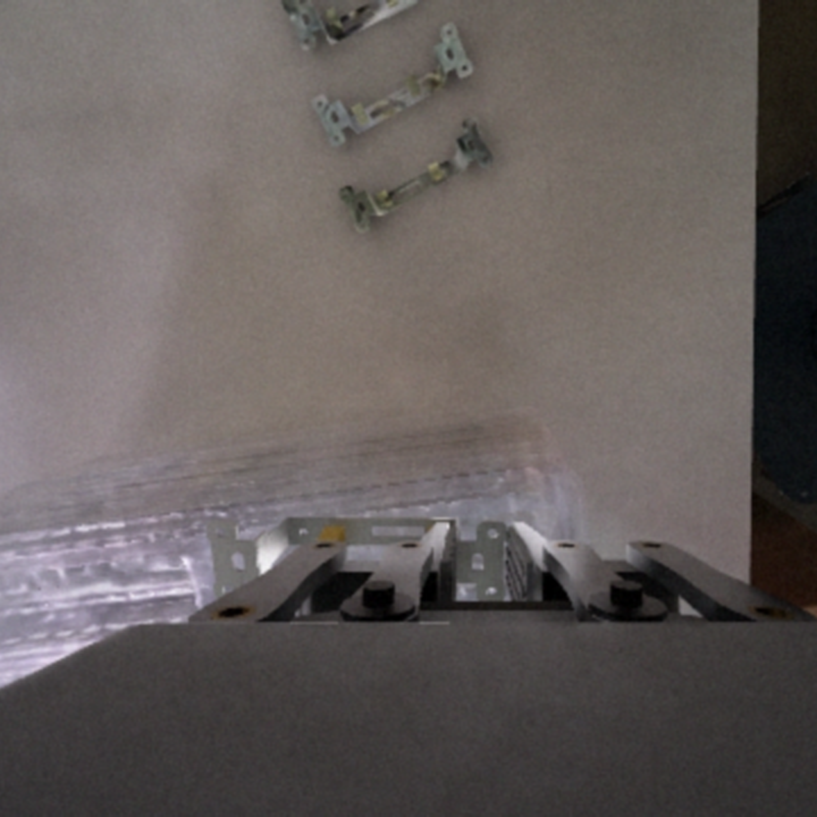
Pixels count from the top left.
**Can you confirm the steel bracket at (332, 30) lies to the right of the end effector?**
no

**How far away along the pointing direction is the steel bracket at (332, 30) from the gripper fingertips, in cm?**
10.6 cm

